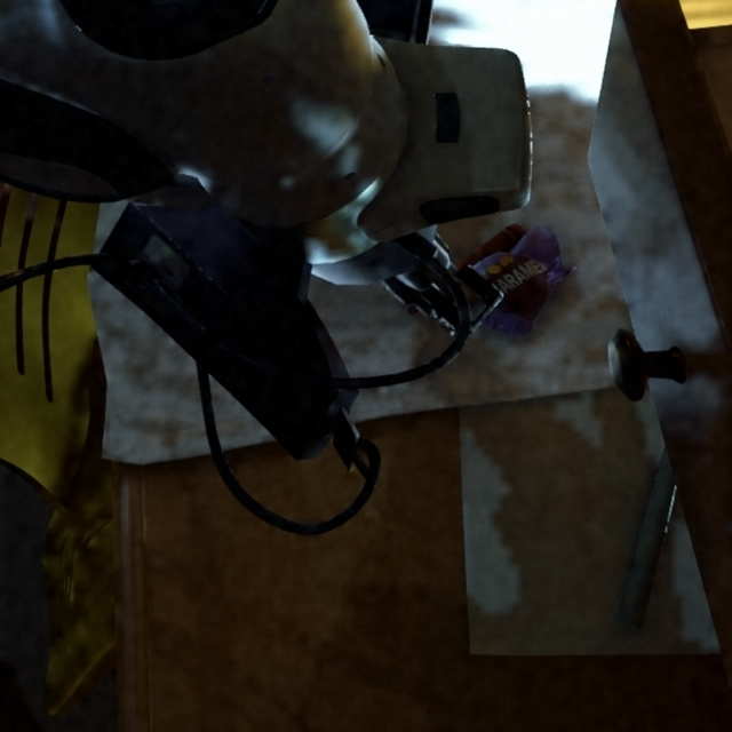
how far between pixel x=49, y=573 and pixel x=588, y=383
In inches, please. No need to be exact.
Answer:
18
Can you estimate how far pixel x=598, y=47 is from pixel x=76, y=491, in inches? No need to be exact.
Answer:
20
How much farther from the viewer is pixel x=76, y=491 than pixel x=453, y=561, in inches? No need to be exact.
Answer:
14
Which is further off, pixel x=49, y=573 or pixel x=598, y=47?
Answer:
pixel x=49, y=573
Check which of pixel x=642, y=437 and pixel x=17, y=368 is farther from the camera.
Answer:
pixel x=17, y=368
Measure pixel x=642, y=437 to pixel x=453, y=561, straight line. In inches, please. No need to be exact.
Answer:
5
please estimate depth for pixel x=588, y=383
In inches, please. No need to be exact.
Answer:
29
